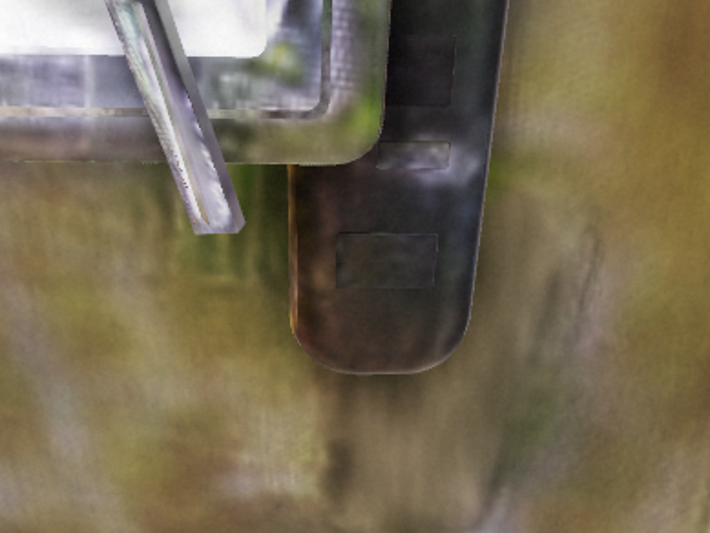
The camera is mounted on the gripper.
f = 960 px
From where the picture was taken, point 314,272 is about 18.1 cm away.
Out of point 420,353 and point 302,57, closest to the camera is point 302,57.
As far as I can tell, point 349,20 is 14.0 cm from the camera.
Point 375,177 sits 16.9 cm from the camera.
The camera's distance to point 396,240 comes out to 17.6 cm.
The z-distance from the camera to point 336,254 is 17.8 cm.
